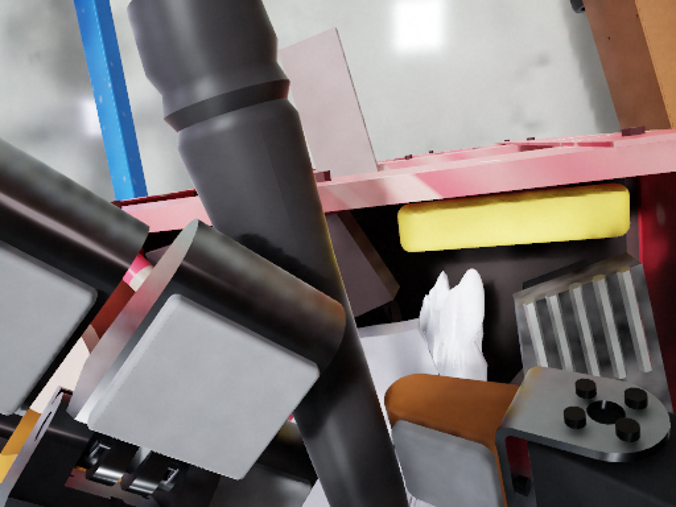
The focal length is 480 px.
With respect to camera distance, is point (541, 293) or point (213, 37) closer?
point (213, 37)

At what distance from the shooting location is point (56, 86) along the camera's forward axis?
0.979m

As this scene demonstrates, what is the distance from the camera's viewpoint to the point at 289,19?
0.830 meters

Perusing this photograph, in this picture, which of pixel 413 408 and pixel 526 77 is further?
pixel 526 77

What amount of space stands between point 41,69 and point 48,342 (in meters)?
1.146

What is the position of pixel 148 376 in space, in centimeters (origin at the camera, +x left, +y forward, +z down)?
(2.6, 6.7, 1.7)

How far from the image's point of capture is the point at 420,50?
2.582 ft

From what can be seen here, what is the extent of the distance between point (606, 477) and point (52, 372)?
0.089 metres

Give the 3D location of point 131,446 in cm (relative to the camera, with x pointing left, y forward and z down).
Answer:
(3.5, 8.1, 3.3)

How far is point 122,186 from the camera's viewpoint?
73.7 centimetres

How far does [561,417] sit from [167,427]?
0.070 m

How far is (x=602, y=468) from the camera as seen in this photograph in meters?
0.084

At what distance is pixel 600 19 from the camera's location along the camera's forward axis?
0.536 metres

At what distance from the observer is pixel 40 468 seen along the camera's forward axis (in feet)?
0.244

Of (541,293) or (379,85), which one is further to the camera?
(379,85)

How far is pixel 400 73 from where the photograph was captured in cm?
80.2

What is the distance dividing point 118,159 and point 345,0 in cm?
44.8
